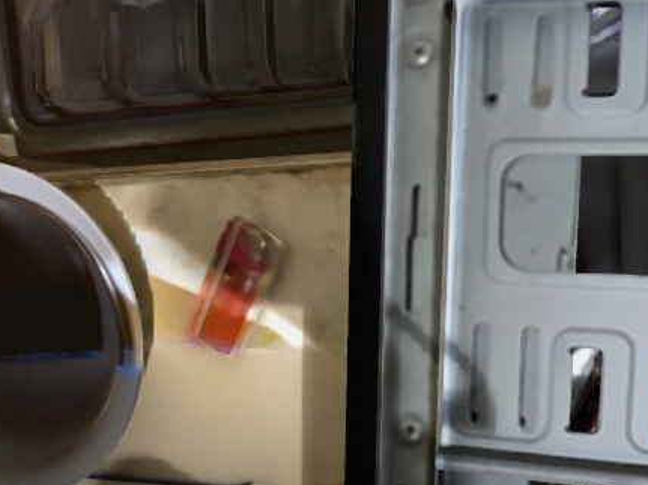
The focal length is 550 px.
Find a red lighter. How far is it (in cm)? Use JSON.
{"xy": [239, 275], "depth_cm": 32.1}
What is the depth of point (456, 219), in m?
0.141
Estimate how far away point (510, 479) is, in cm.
14.4
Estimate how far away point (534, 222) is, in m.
0.137
